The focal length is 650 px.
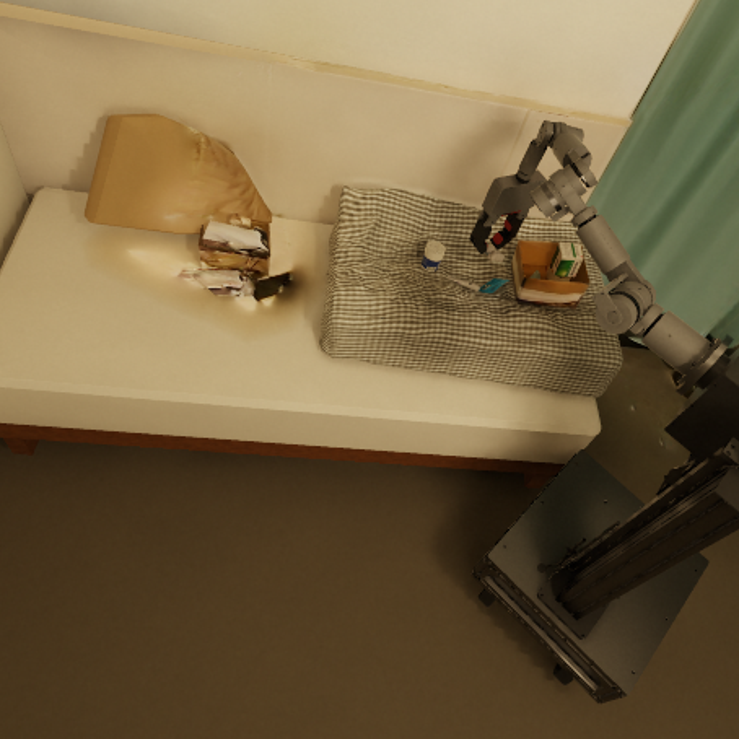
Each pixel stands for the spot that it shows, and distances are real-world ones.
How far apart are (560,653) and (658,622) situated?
0.296 m

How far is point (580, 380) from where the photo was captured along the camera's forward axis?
2.042m

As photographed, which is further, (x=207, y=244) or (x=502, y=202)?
(x=207, y=244)

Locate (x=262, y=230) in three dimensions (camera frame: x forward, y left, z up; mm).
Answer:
(2163, 346, 459)

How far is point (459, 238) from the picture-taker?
2.209 meters

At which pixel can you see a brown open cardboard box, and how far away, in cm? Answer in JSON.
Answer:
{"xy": [537, 251], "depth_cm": 212.6}

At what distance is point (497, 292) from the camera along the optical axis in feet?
6.769

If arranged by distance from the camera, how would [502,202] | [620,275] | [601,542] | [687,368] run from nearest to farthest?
[687,368], [620,275], [601,542], [502,202]

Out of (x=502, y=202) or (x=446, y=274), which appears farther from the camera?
(x=446, y=274)

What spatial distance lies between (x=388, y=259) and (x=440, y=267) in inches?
6.90

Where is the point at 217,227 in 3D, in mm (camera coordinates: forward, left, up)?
(2098, 478, 453)

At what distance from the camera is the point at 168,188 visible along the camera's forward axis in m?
2.056

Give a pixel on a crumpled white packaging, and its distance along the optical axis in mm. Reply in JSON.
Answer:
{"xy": [231, 282], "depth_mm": 2146}

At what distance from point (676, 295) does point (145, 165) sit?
209.8cm

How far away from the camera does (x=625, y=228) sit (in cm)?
246.1

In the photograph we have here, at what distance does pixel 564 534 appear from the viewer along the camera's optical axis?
197.0 cm

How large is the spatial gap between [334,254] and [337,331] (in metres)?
0.304

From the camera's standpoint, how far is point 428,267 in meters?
2.101

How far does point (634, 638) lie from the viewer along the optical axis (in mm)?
1833
